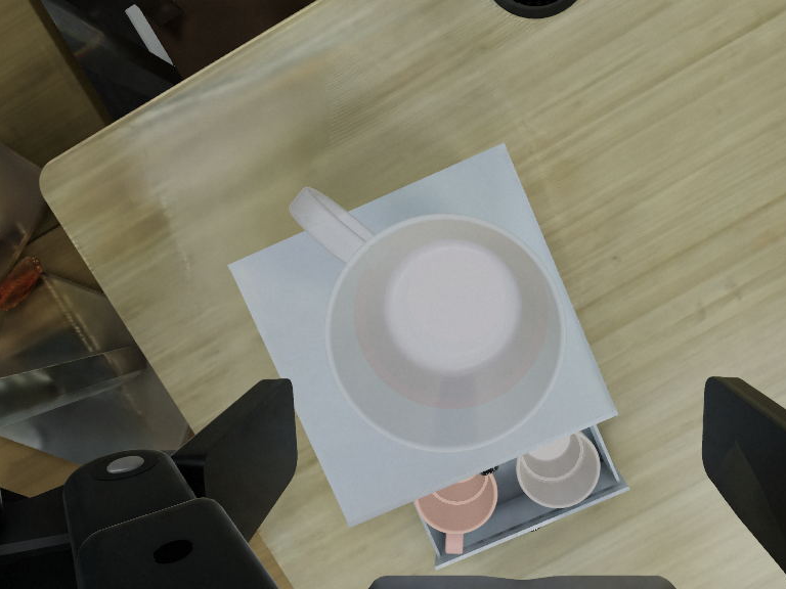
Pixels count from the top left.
Query: Can I get the width of the white cup at (x=471, y=302) in mm? Reply in plain English.
Result: Somewhere near 73 mm.
Query: How far is the white cup at (x=471, y=302) from me, looking through this camera in mm? Reply in plain English.
Result: I'd estimate 230 mm.
